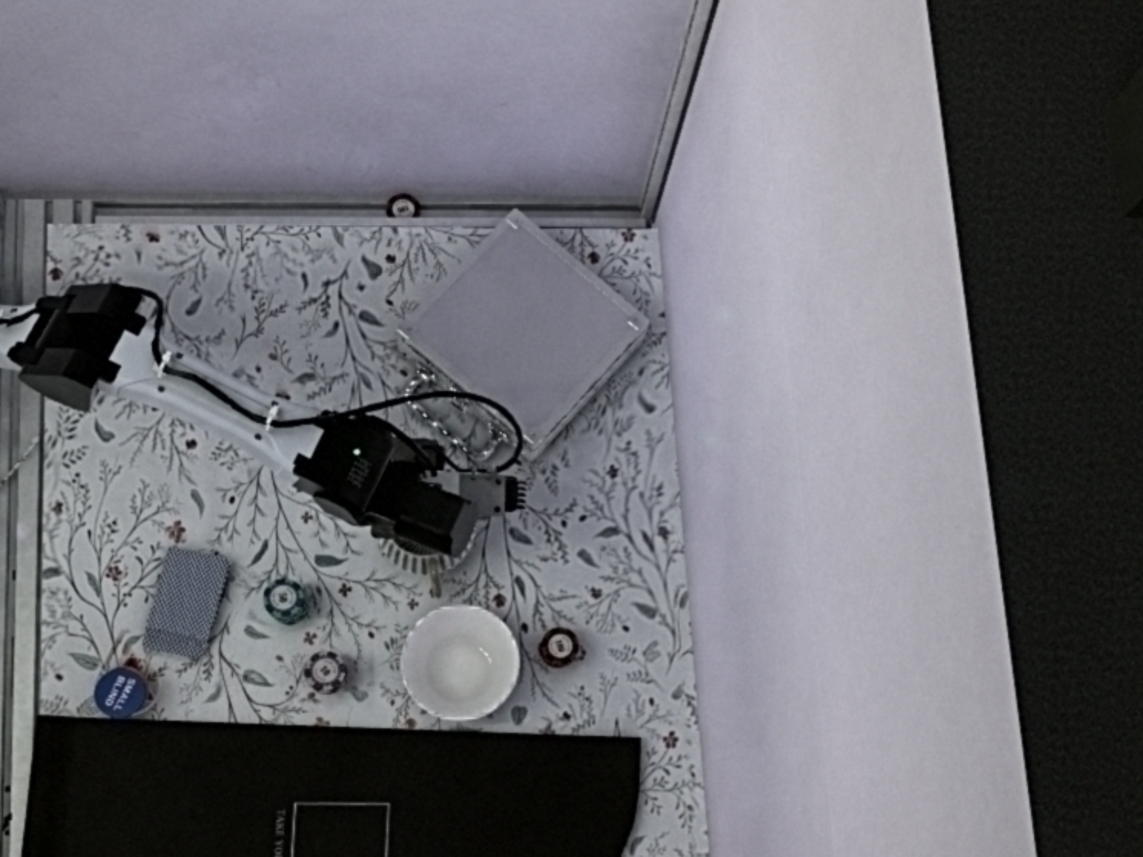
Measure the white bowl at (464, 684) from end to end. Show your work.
Real size ≈ 12.2 cm
Edges: (400, 662), (519, 662)
Size in pixels = 519 − 400 = 119 px
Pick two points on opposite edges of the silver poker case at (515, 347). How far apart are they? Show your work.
Real size ≈ 20.5 cm
Edges: (442, 280), (581, 408)
Size in pixels = √((581 − 442)² + (408 − 280)²) = 189 px
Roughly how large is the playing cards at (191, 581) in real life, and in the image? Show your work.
Real size ≈ 9.0 cm
Edges: (176, 634), (200, 552)
Size in pixels = √((200 − 176)² + (634 − 552)²) = 85 px
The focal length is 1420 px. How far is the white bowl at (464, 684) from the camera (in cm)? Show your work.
Depth = focal length × real size / size in pixels = 1420 × 12.2 / 119 = 145.6 cm
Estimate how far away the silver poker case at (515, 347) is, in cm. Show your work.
Depth = focal length × real size / size in pixels = 1420 × 20.5 / 189 = 154.0 cm
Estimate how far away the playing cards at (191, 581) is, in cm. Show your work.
Depth = focal length × real size / size in pixels = 1420 × 9.0 / 85 = 150.4 cm
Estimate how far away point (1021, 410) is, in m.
2.546
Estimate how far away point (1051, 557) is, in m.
2.494
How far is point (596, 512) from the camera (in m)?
1.595
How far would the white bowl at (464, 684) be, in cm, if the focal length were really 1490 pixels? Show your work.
Depth = focal length × real size / size in pixels = 1490 × 12.2 / 119 = 152.8 cm
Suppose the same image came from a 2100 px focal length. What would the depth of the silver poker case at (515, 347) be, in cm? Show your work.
Depth = focal length × real size / size in pixels = 2100 × 20.5 / 189 = 227.8 cm
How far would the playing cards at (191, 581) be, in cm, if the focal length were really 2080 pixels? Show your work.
Depth = focal length × real size / size in pixels = 2080 × 9.0 / 85 = 220.2 cm
